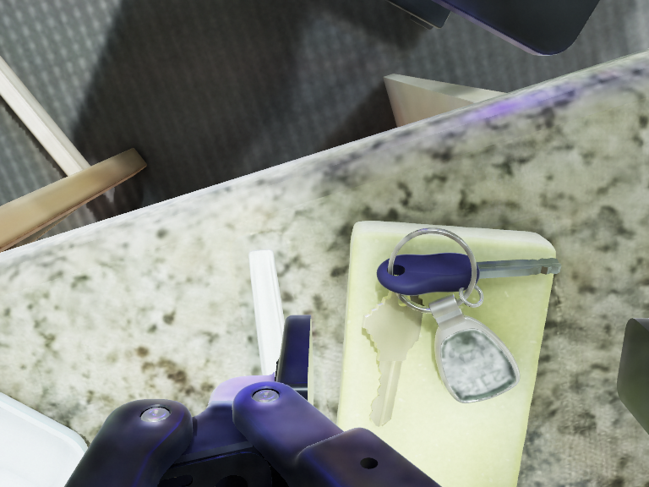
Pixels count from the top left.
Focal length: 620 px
Q1. If I drew a straight line from the wooden chair at (111, 172) to pixel (317, 415), how long would it be, in centimeters? Format: JSON
A1. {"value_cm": 100.2}

Q2. Which is the more distant of pixel (466, 312) and the wooden chair at (111, 172)? Format: JSON
A2. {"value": "wooden chair at (111, 172)"}

Q3. Find the distance between pixel (466, 312) and pixel (360, 355). Answer in centimeters. Format: JSON
A3. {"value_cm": 3.9}

Q4. distance from camera to pixel (449, 199), in centimeters? Format: JSON
A4. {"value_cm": 22.1}

Q5. For this photo, is pixel (475, 292) or pixel (60, 24) closer to the camera? Format: JSON
A5. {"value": "pixel (475, 292)"}

Q6. what depth is pixel (360, 355) at
Answer in centimeters. Format: JSON
A6. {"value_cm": 21.6}

Q7. Estimate the distance from the camera to pixel (244, 72). Answer in centimeters. Format: JSON
A7. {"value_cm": 114.7}

Q8. Pixel (317, 415) — depth, in centimeters? Format: JSON
A8. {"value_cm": 10.3}

